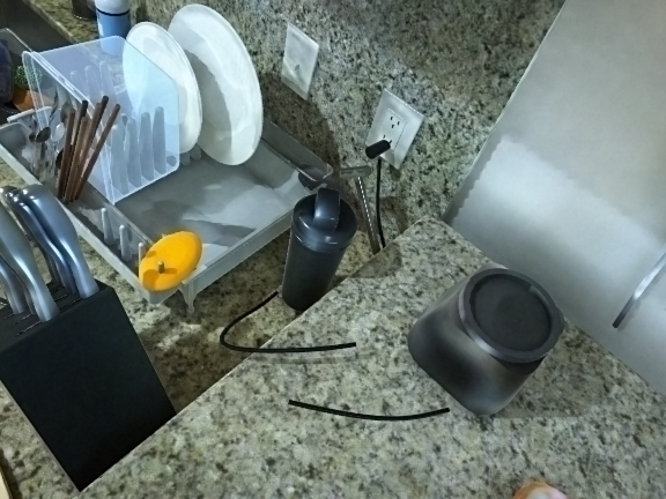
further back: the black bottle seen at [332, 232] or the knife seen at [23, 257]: The black bottle
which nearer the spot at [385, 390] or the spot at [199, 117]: The spot at [385, 390]
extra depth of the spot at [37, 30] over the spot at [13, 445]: 613 millimetres
